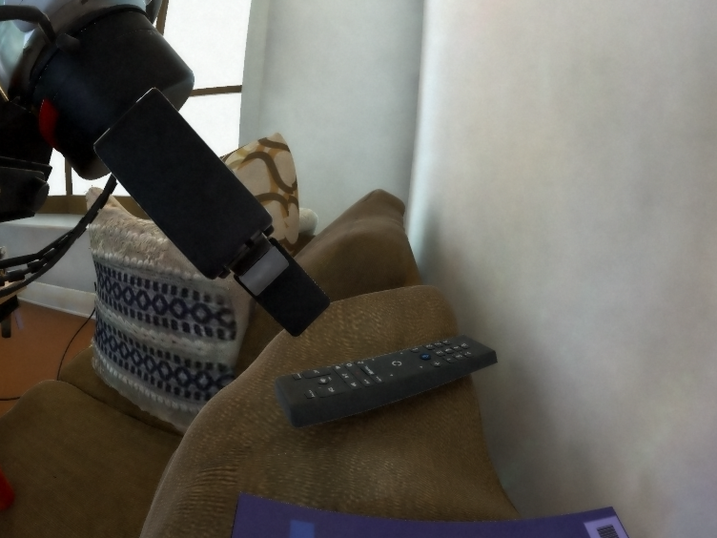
<question>Which lies at the greater depth: the point at [439, 146] or the dark gray remote control near [352, 380]?</question>
<answer>The point at [439, 146]</answer>
<question>How much is the distance from the point at [431, 249] to the point at [504, 398] (metres)?</question>
<answer>0.602 m</answer>
<question>the point at [504, 398] further than 0.2 m from cam</question>
<answer>Yes</answer>
<question>Looking at this photo, would you say the point at [59, 402] is nearer to the camera than the point at [440, 198]?</question>
<answer>Yes</answer>
<question>Which has the larger distance to the camera, the point at [492, 121] or the point at [431, 249]?</question>
<answer>The point at [431, 249]</answer>
<question>The point at [165, 457] closer than 0.3 m to the lens?</question>
<answer>No</answer>
